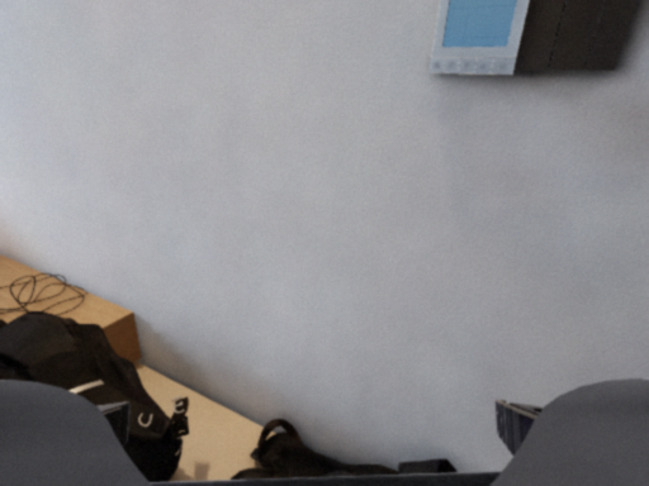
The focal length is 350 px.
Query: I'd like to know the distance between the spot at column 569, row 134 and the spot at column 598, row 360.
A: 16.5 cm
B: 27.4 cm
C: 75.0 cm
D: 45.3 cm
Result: B
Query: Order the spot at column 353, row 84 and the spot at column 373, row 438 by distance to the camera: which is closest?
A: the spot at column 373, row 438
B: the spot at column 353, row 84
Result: B
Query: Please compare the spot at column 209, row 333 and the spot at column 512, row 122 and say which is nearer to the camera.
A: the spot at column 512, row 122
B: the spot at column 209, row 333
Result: A
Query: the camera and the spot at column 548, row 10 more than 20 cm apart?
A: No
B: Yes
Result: B
